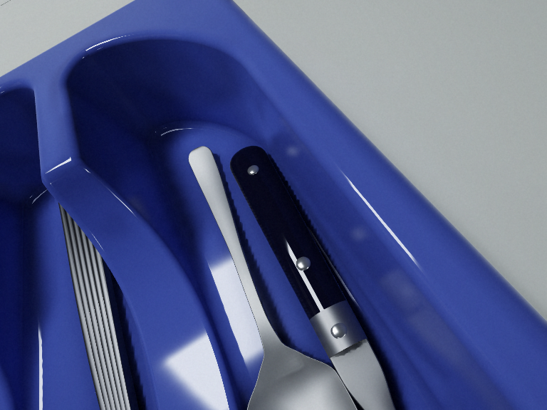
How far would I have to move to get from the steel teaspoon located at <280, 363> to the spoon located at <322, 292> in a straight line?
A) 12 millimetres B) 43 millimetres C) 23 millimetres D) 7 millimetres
C
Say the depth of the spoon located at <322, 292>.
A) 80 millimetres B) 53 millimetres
A
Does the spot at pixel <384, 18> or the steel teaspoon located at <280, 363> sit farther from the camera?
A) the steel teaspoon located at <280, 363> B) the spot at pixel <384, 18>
B
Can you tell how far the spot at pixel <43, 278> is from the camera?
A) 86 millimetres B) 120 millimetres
B
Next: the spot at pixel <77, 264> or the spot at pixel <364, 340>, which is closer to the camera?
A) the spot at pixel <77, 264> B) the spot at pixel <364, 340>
B
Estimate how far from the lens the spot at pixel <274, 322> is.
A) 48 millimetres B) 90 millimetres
B
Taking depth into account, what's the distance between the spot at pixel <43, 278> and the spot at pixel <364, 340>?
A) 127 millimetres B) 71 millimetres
A
